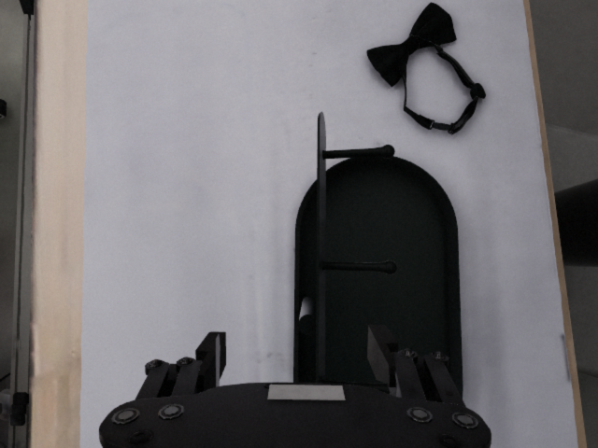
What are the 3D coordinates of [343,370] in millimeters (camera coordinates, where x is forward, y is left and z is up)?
(380, -45, -150)

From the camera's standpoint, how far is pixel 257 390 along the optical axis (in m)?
0.100

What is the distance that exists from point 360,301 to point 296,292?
0.224ft

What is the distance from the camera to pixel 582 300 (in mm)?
729

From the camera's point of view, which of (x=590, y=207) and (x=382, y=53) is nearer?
(x=382, y=53)

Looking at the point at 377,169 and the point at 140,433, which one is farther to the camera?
the point at 377,169

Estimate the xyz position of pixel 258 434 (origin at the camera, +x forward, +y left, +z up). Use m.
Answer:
(0.082, 0.009, -0.047)

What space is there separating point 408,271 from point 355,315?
0.235 feet

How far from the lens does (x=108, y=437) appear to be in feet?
0.264

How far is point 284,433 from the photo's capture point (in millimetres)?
82

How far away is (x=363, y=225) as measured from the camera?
1.289 ft

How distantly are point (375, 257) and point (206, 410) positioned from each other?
0.315 m

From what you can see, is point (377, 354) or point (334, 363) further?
point (334, 363)

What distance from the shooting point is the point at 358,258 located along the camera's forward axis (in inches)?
15.35

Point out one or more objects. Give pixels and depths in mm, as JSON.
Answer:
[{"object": "black bow tie", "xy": [440, 22], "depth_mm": 400}]

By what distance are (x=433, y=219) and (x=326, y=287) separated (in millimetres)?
132

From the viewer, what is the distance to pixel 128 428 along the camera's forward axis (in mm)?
83

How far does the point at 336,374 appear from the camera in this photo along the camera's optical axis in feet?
1.247
